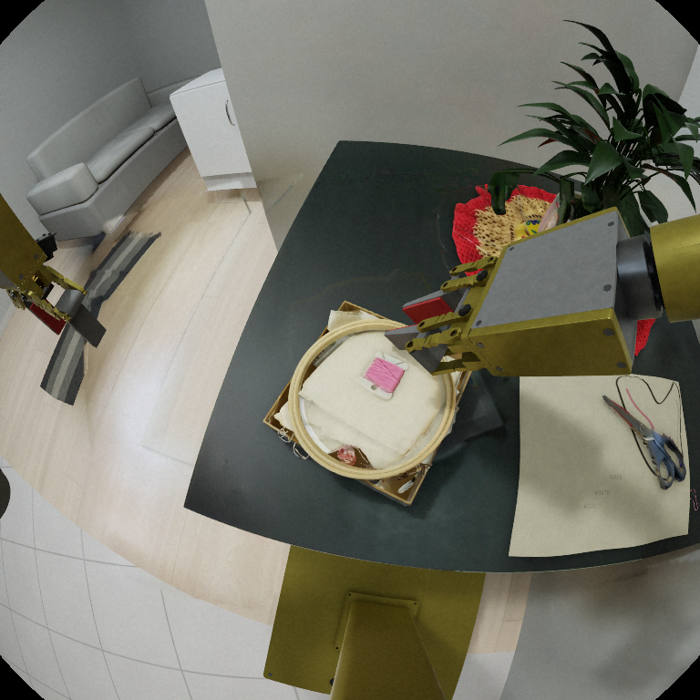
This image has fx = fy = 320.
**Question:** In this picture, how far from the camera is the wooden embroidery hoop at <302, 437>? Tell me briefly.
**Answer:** That's 279 millimetres.

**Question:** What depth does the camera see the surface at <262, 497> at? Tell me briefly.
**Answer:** It's roughly 308 millimetres from the lens.

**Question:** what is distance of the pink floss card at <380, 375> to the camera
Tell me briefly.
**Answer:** The depth is 298 millimetres.

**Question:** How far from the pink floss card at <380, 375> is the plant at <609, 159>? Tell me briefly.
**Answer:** I get 359 millimetres.

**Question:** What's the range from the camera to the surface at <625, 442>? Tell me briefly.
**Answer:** 293 millimetres from the camera.

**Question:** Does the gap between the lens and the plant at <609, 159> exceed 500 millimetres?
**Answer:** No

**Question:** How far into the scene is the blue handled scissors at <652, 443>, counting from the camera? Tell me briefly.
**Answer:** The camera is 276 millimetres from the blue handled scissors at <652, 443>.

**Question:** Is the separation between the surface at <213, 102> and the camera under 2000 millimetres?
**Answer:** Yes

